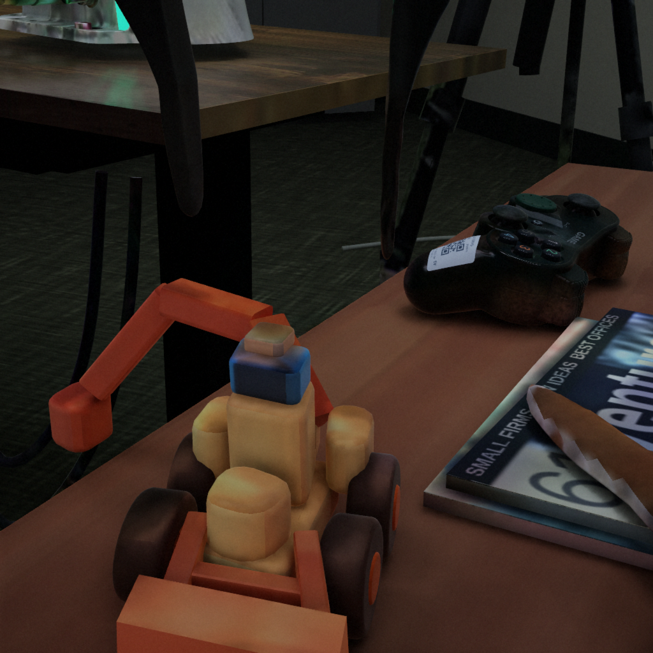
The distance from the camera to the black gamepad near (523, 265) is 51.1 centimetres.
The distance from the toy excavator near (236, 490) to the black gamepad near (523, 265) is 27.0 centimetres.
Of pixel (405, 199) and the toy excavator near (236, 490), the one in front from the camera's view is the toy excavator near (236, 490).
The distance between the lens and pixel (144, 264) is 217.6 centimetres.
Checking pixel (449, 114) against pixel (126, 48), the farther from the camera turns out to be pixel (449, 114).
In the real scene, pixel (126, 48) and pixel (605, 213) are separated by 46.0 centimetres, point to point.
